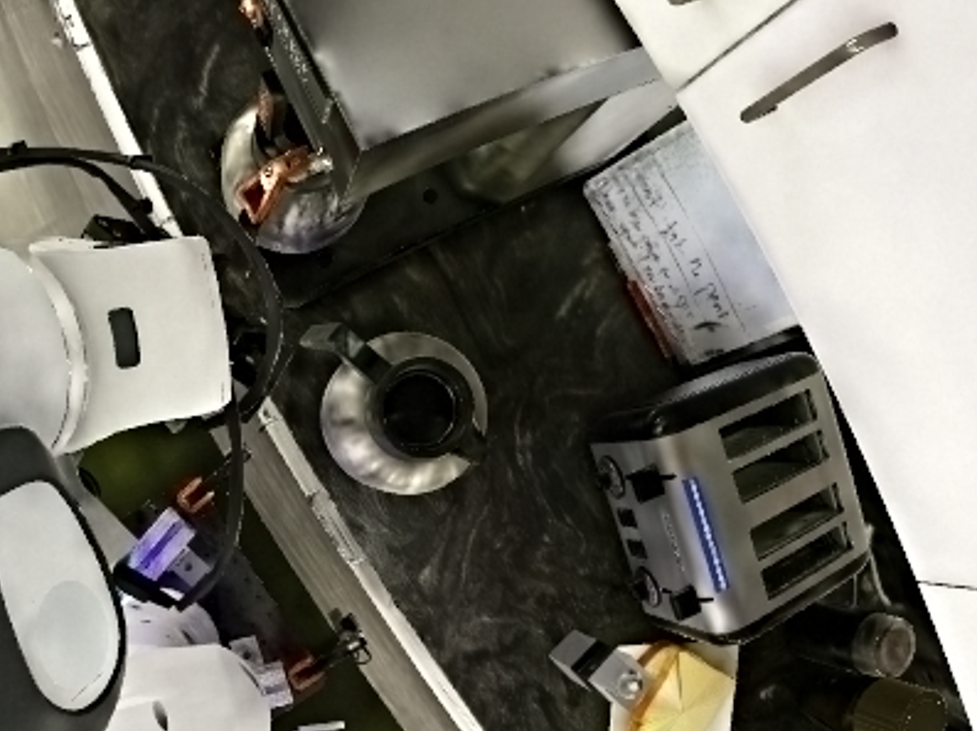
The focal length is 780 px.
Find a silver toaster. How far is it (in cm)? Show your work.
Location: (761, 498)
Endpoints: (692, 381), (772, 627)
Span in pixels = √((772 - 692)² + (627 - 381)²) = 259 px
Actual span ≈ 28.4 cm
Depth = focal length · actual span / span in pixels = 780 · 28.4 / 259 = 85.5 cm
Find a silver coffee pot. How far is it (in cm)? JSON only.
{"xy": [377, 414], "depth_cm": 69.3}
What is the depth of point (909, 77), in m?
0.34
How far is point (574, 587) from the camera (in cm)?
91.3
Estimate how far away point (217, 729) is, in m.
0.47
